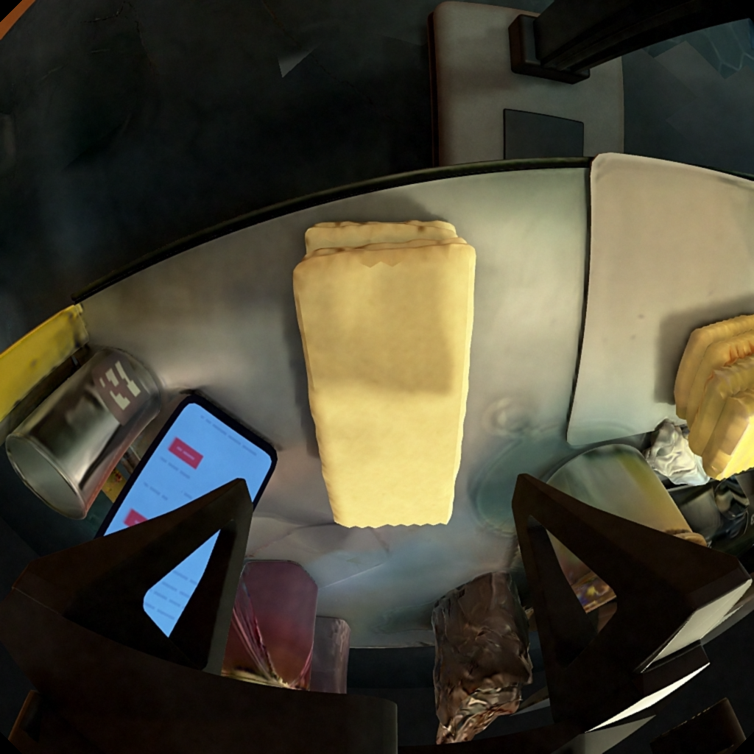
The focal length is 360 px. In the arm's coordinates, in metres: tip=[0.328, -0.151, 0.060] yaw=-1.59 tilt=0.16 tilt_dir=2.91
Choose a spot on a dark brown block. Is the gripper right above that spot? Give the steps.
Dark brown block: at (471, 668)
Going straight down, the gripper lands at: (385, 404)
Error right in the picture ≈ 0.091 m
Error up in the picture ≈ -0.347 m
Picture right, in the arm's axes = (cos(yaw), sin(yaw)) = (cos(-1.59), sin(-1.59)) = (-0.019, -1.000)
Picture up, in the arm's axes = (-sin(yaw), cos(yaw)) = (1.000, -0.019)
Move = error right · picture right + error up · picture up = 0.091 · (-0.019, -1.000) + (-0.347) · (1.000, -0.019) = (-0.349, -0.084) m
New position = tip + move = (0.328, -0.151) + (-0.349, -0.084) = (-0.021, -0.235) m
Length of the move = √((-0.349)² + (-0.084)²) = 0.359 m
Lined up (within 0.02 m)? 0.359 ≥ 0.02, so no
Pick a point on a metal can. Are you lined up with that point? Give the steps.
Metal can: at (128, 397)
Going straight down, the gripper lands at: (385, 404)
Error right in the picture ≈ -0.175 m
Error up in the picture ≈ -0.021 m
Picture right, in the arm's axes = (cos(yaw), sin(yaw)) = (cos(-1.59), sin(-1.59)) = (-0.019, -1.000)
Picture up, in the arm's axes = (-sin(yaw), cos(yaw)) = (1.000, -0.019)
Move = error right · picture right + error up · picture up = -0.175 · (-0.019, -1.000) + (-0.021) · (1.000, -0.019) = (-0.018, 0.175) m
New position = tip + move = (0.328, -0.151) + (-0.018, 0.175) = (0.310, 0.024) m
Length of the move = √((-0.018)² + 0.175²) = 0.176 m
Lined up (within 0.02 m)? 0.176 ≥ 0.02, so no
